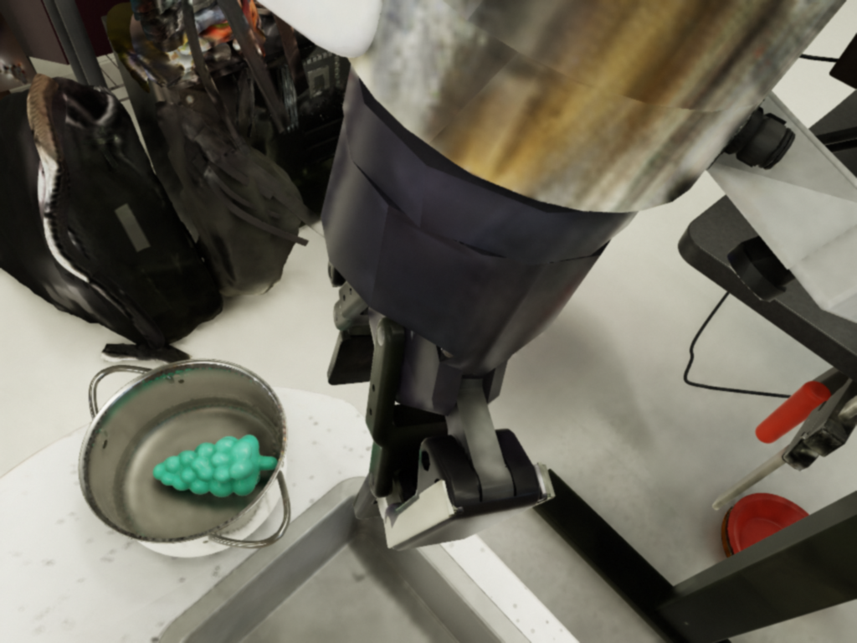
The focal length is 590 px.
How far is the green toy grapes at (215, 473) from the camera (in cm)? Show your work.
Physical size ~ 3.6 cm
Edges: (213, 443), (217, 496)
Size in pixels = sqrt((217 - 213)**2 + (496 - 443)**2) = 53 px
Depth = focal length * physical size / size in pixels = 590 * 3.6 / 53 = 40.1 cm
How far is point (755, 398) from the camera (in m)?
1.21
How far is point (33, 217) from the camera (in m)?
1.01
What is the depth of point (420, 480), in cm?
16.3
